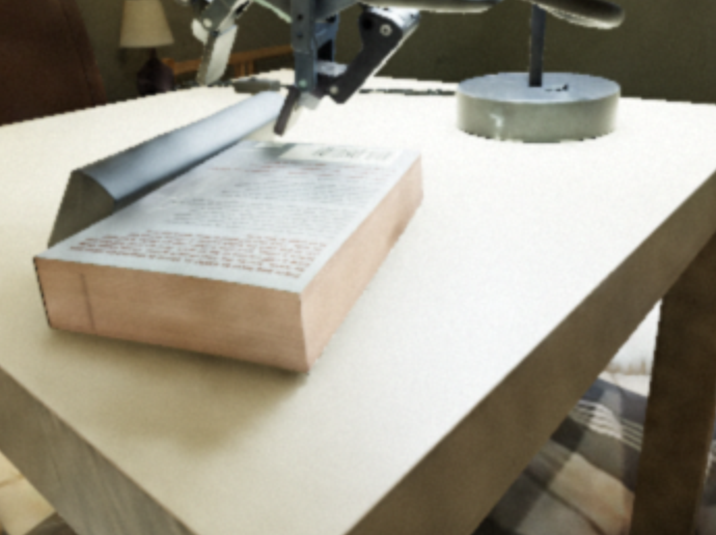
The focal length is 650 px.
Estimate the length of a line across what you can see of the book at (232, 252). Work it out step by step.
Actual size ≈ 12.8 cm
Opposite edges: (62, 240), (383, 263)
Apparent size = √((383 − 62)² + (263 − 240)²) = 322 px
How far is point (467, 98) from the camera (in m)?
0.48
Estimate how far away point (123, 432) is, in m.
0.19
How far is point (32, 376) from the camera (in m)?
0.22
